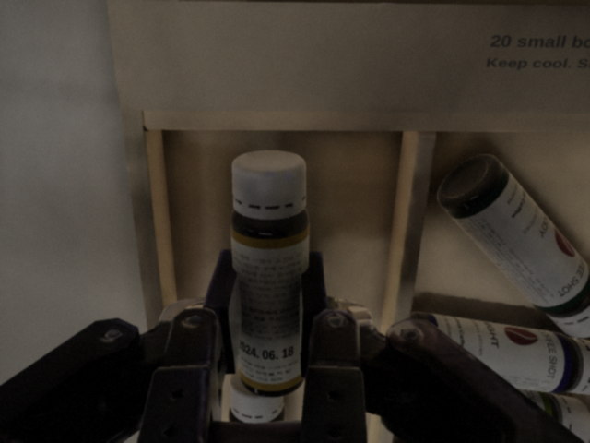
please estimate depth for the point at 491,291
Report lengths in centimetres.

It's 20.4 cm away.

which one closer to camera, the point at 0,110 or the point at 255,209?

It looks like the point at 255,209 is nearer.

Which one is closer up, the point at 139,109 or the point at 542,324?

The point at 139,109 is nearer.

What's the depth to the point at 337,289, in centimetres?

20.2 cm, roughly.

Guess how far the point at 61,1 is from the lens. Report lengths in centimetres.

Close to 15.9 cm.

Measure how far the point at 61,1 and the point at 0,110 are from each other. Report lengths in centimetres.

It's about 4.3 cm.

